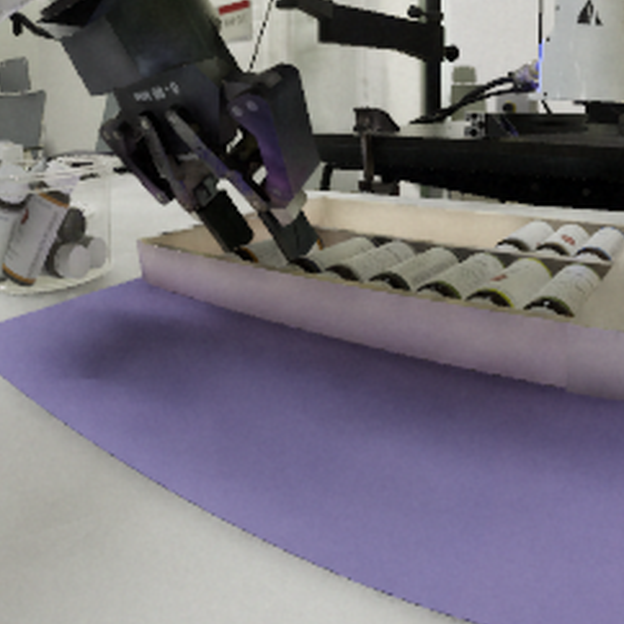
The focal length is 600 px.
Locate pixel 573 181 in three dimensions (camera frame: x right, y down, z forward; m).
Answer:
(0.307, -0.148, 0.640)

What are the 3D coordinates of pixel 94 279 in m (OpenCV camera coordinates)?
(-0.142, -0.017, 0.373)

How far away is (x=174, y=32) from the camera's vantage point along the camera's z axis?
0.228m

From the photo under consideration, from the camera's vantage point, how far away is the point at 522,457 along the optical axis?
0.168 metres

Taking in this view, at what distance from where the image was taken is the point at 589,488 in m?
0.147

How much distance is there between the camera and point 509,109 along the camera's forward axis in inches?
41.93

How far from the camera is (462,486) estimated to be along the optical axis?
0.159 meters

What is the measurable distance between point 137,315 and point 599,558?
245 mm

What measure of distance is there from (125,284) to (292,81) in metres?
0.177

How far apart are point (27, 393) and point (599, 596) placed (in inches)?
8.15

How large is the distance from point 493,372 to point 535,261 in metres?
0.081

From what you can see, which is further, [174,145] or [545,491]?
[174,145]

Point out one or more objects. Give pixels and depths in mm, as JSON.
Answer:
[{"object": "purple mat", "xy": [584, 491], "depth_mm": 147}, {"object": "light wooden tray", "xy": [511, 341], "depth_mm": 208}, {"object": "clear plastic bowl", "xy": [32, 217], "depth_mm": 327}]

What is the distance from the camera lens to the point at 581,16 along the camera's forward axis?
2.019ft

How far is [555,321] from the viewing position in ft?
0.637

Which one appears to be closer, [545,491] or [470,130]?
[545,491]

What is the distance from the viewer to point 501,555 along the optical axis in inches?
5.13

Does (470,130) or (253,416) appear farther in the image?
(470,130)
